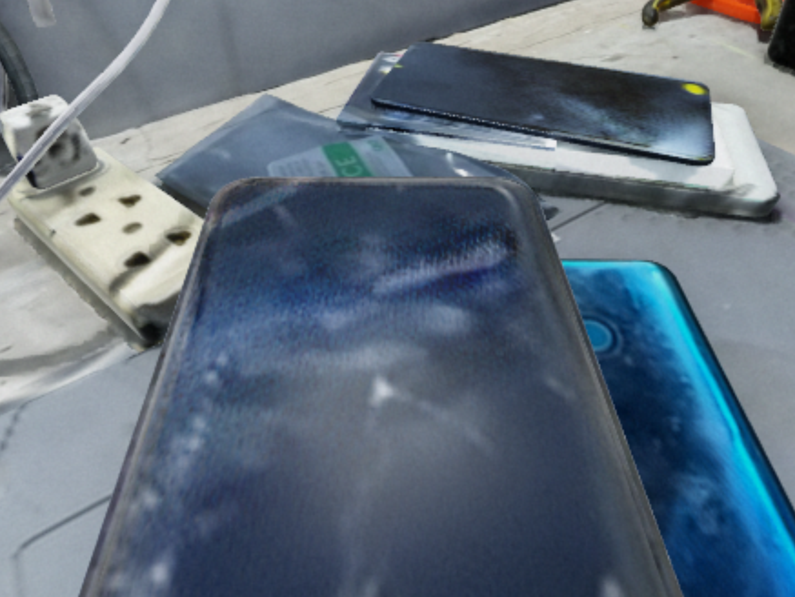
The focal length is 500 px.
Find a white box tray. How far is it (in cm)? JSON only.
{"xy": [663, 170], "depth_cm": 21.0}
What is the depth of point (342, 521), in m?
0.08
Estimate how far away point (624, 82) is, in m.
0.24
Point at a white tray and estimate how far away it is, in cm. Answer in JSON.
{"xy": [748, 177], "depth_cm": 21.3}
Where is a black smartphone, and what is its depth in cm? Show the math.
Pixel: (472, 93)
Endpoints: (391, 68), (712, 126)
Span in the image = sqrt((712 - 391)^2 + (126 - 68)^2) = 326 px
Actual span: about 15.2 cm
Distance from the camera = focal length * actual span / span in the image = 500 * 15.2 / 326 = 23.3 cm
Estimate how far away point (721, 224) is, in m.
0.21
